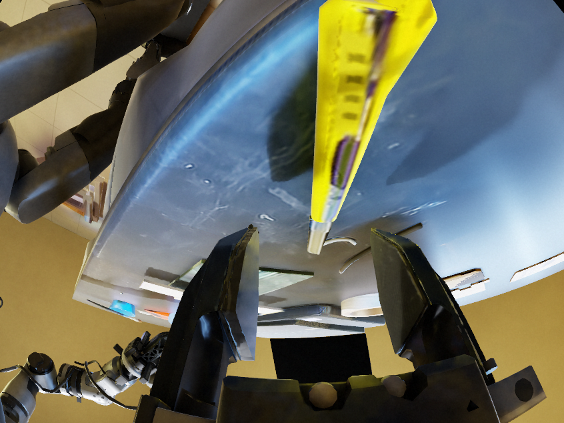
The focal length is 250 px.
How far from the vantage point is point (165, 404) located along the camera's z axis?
31mm

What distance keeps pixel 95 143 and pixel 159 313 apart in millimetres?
499

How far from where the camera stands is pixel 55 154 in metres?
0.278

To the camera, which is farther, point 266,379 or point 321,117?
point 321,117

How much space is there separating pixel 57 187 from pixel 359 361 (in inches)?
28.17

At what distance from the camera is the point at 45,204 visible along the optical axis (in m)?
0.275

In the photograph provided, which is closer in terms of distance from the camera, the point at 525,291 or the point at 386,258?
the point at 386,258

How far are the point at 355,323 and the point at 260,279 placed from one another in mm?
305

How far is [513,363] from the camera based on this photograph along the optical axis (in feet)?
1.942

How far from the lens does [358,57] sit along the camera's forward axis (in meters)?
0.052

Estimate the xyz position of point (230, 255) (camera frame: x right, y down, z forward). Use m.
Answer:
(-0.015, 0.013, 0.071)

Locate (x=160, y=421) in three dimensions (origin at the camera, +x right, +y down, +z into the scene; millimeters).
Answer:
(-20, 33, 26)

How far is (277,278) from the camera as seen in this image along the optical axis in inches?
9.04

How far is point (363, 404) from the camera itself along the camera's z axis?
2.1cm

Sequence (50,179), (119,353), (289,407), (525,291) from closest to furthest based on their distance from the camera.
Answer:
(289,407)
(50,179)
(119,353)
(525,291)

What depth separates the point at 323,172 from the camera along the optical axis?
91mm

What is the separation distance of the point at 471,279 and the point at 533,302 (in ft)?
3.262
